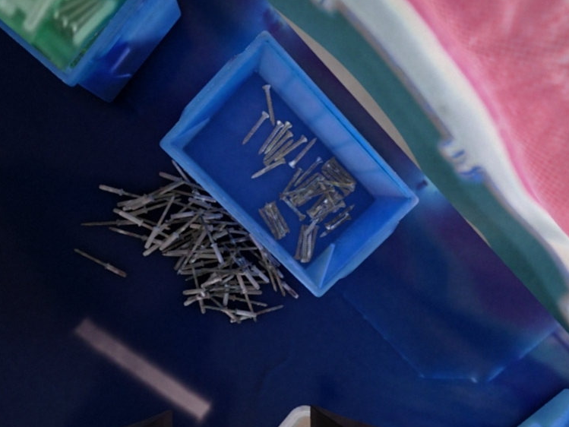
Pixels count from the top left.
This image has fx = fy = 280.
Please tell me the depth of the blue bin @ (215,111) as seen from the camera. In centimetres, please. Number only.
21.3
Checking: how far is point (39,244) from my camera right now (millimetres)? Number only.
205
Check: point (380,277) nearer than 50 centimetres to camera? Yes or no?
Yes
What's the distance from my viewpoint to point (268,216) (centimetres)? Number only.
22.7
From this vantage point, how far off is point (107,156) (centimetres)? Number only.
20.9
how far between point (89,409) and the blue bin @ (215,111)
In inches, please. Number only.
11.0
